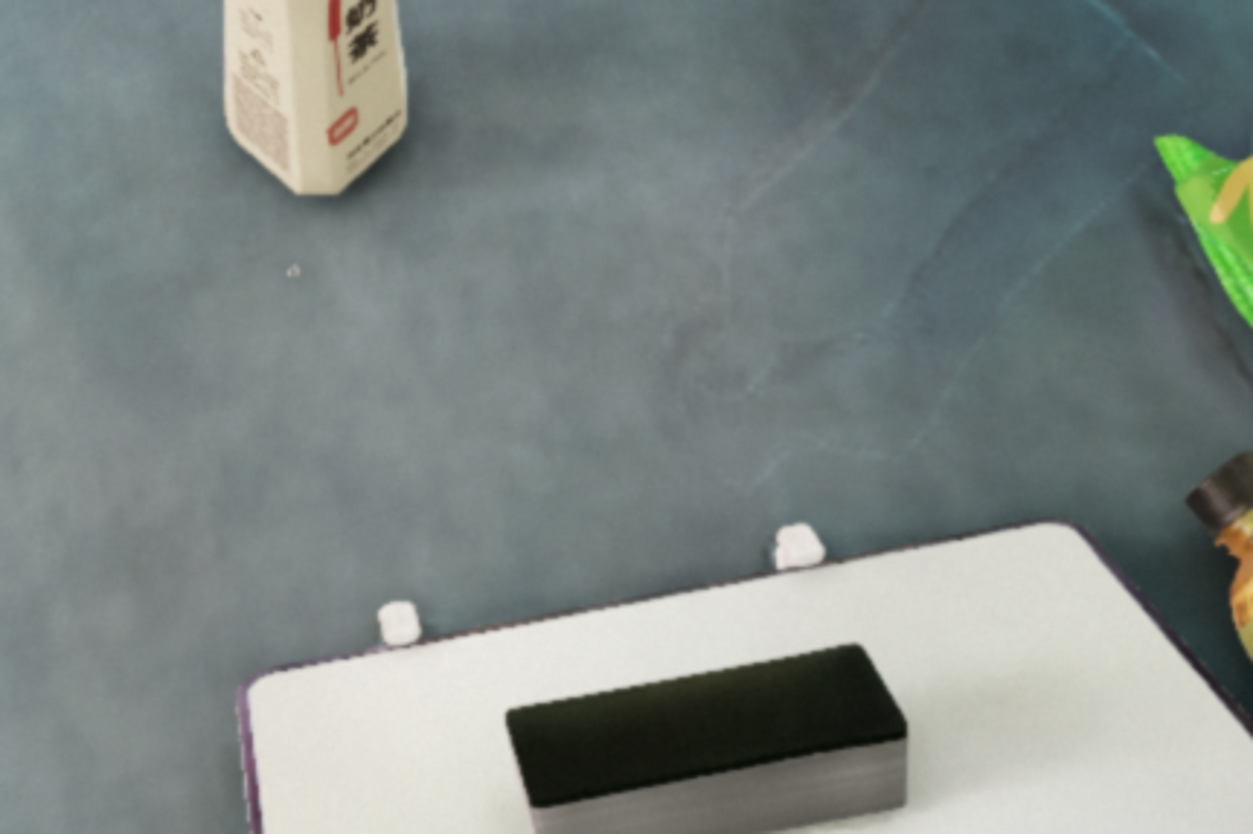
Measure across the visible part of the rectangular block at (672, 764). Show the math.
Actual size ≈ 11.2 cm
Opposite edges: (520, 794), (906, 719)
Apparent size = √((906 − 520)² + (794 − 719)²) = 393 px
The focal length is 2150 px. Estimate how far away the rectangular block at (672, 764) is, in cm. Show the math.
Depth = focal length × actual size / apparent size = 2150 × 11.2 / 393 = 61.3 cm
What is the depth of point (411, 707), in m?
0.709
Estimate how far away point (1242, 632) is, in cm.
73.8
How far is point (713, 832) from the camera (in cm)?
61.6
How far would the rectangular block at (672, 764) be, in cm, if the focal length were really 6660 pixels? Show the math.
Depth = focal length × actual size / apparent size = 6660 × 11.2 / 393 = 189.8 cm
